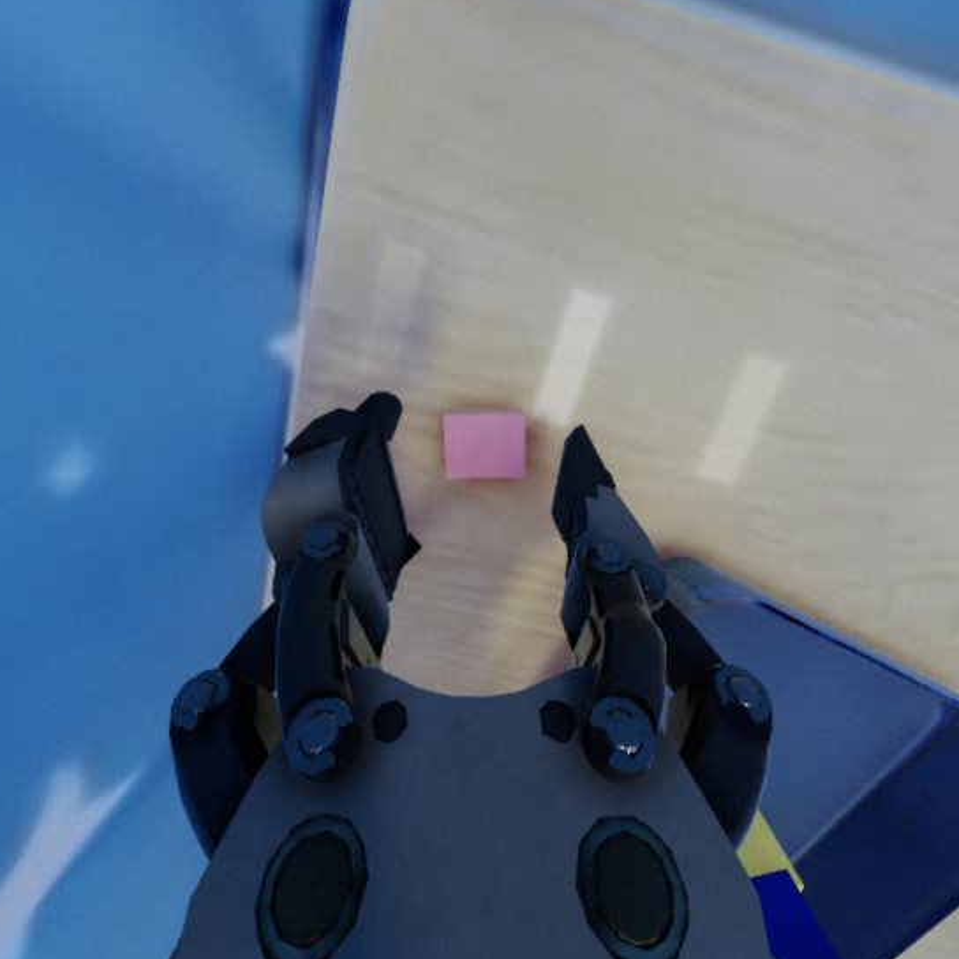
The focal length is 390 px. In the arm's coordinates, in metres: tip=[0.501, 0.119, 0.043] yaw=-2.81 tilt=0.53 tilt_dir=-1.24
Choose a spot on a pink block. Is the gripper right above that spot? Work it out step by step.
Pink block: at (482, 453)
Going straight down, the gripper lands at: (482, 437)
Error right in the picture ≈ -0.001 m
Error up in the picture ≈ -0.006 m
Picture right, in the arm's axes = (cos(yaw), sin(yaw)) = (cos(-2.81), sin(-2.81)) = (-0.946, -0.326)
Picture up, in the arm's axes = (-sin(yaw), cos(yaw)) = (0.326, -0.946)
Move = error right * picture right + error up * picture up = -0.001 * (-0.946, -0.326) + (-0.006) * (0.326, -0.946) = (-0.001, 0.006) m
Target = tip + move = (0.501, 0.119) + (-0.001, 0.006) = (0.500, 0.125) m
Distance to move = sqrt((-0.001)^2 + 0.006^2) = 0.006 m
Lined up (within 0.02 m)? 0.006 < 0.02, so yes
